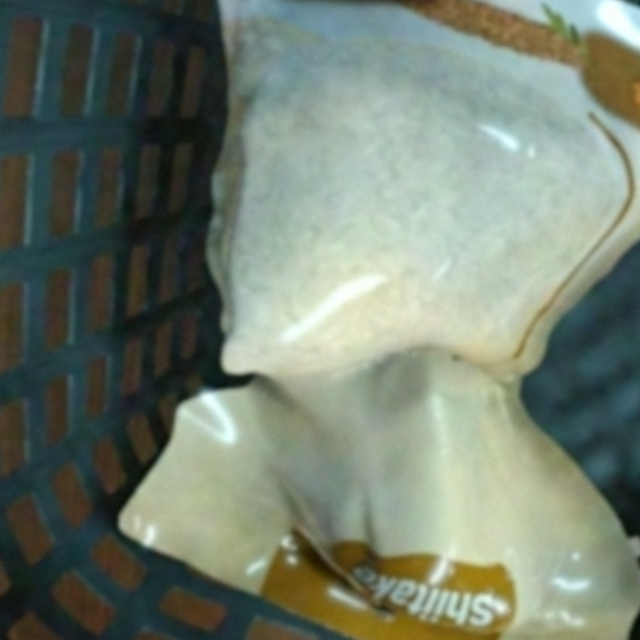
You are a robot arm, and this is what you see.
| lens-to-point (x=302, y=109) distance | 13.2 cm |
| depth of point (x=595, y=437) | 29.1 cm |
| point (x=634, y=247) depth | 26.6 cm |
